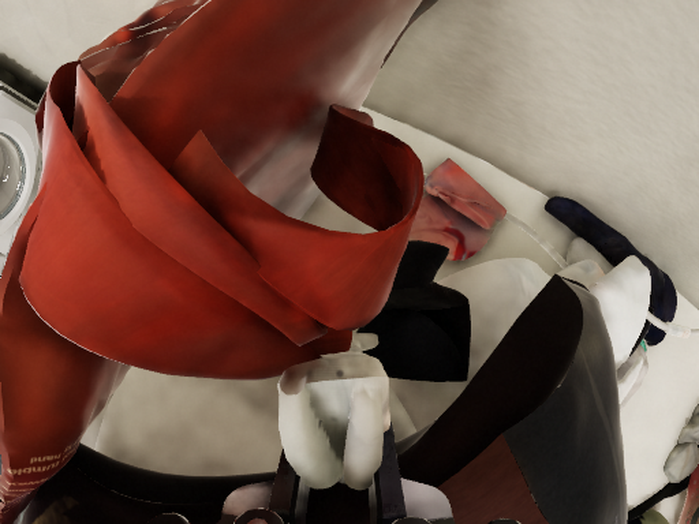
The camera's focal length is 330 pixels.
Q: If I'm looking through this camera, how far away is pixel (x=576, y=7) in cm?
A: 11.1
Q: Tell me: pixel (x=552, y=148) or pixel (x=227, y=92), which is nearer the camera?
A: pixel (x=227, y=92)
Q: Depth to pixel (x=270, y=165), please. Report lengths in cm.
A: 12.9
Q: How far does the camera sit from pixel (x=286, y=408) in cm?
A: 7.8
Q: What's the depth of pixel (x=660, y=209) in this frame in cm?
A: 20.9
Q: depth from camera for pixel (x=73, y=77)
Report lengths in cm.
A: 7.0
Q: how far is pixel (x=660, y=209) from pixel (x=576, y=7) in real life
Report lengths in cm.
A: 21.0
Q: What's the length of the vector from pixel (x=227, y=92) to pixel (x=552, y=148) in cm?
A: 27.5
